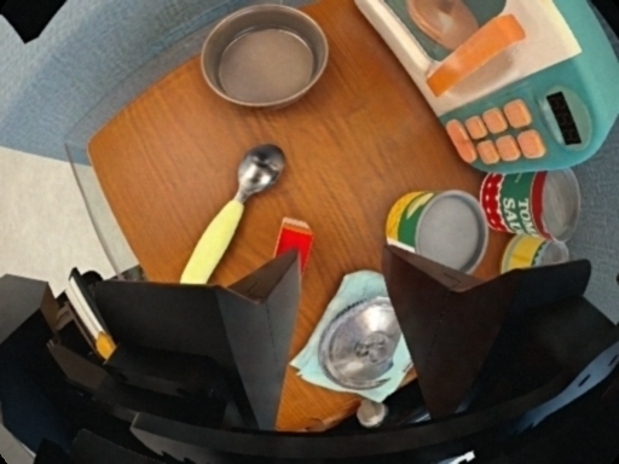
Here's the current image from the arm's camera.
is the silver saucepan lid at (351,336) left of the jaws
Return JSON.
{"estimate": false}

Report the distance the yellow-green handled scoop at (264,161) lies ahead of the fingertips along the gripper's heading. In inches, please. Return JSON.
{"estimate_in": 3.6}

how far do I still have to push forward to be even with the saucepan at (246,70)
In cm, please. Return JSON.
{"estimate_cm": 12.2}

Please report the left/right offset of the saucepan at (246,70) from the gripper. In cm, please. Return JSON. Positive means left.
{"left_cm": 6.9}

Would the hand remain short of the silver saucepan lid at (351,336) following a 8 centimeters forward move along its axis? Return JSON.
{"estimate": false}

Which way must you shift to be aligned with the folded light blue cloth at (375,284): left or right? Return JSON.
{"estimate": "right"}

